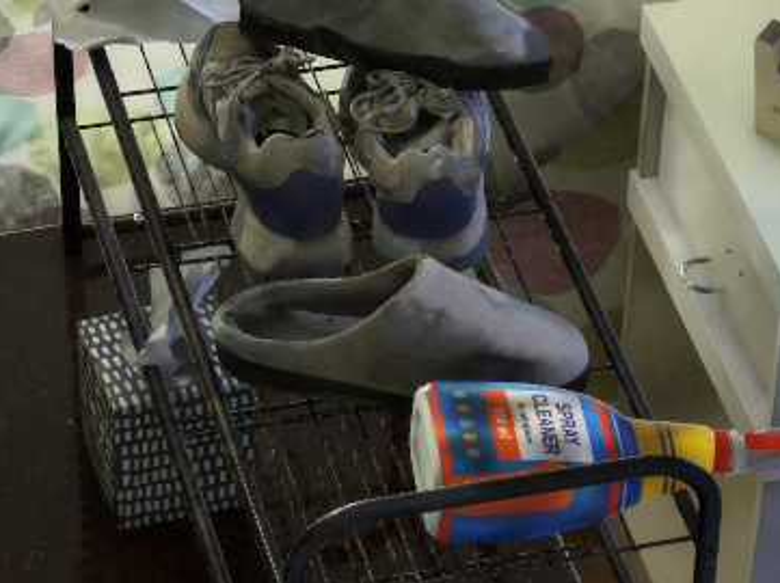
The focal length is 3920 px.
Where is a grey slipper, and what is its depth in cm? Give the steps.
Location: (361, 320)
Endpoints: (222, 364), (555, 314)
Size in pixels = √((555 - 222)² + (364 - 314)²) = 337 px
True size ≈ 23.5 cm
Depth = focal length · true size / size in pixels = 3920 · 23.5 / 337 = 273.4 cm
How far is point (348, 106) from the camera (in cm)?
293.0
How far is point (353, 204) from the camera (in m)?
3.41
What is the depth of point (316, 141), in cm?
278.8
